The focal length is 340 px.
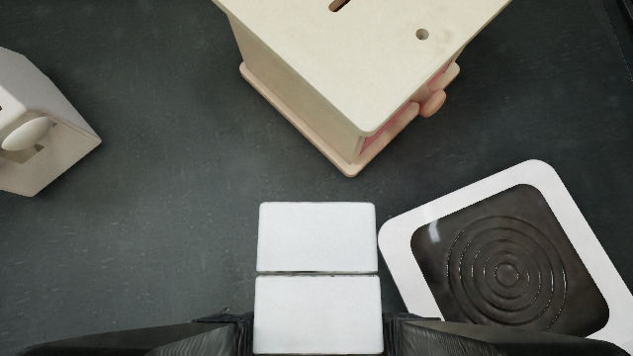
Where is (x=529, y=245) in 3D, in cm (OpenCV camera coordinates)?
(15.8, 5.0, 25.4)

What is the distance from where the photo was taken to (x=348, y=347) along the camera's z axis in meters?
0.095

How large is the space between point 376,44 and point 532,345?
19.2 centimetres

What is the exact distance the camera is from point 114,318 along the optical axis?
272mm

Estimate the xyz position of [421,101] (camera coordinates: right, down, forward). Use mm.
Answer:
(79, -58, 257)

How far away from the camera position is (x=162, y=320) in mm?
272

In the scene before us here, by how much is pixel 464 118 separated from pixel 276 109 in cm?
17.5

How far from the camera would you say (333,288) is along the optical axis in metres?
0.100

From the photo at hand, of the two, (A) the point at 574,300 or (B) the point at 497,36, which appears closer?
(A) the point at 574,300

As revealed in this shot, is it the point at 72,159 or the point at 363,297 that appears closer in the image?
the point at 363,297

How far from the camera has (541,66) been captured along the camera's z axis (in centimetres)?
33.1

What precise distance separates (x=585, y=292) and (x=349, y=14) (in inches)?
10.04

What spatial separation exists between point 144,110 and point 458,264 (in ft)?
0.985

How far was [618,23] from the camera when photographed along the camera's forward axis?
1.127ft

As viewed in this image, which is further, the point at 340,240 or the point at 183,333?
the point at 340,240

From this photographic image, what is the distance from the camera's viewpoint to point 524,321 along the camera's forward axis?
9.48 inches

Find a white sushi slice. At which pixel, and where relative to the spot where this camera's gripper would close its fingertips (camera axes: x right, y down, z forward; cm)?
[285,327], offset (-0.9, -1.0, -2.9)

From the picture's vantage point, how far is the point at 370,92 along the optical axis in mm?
202
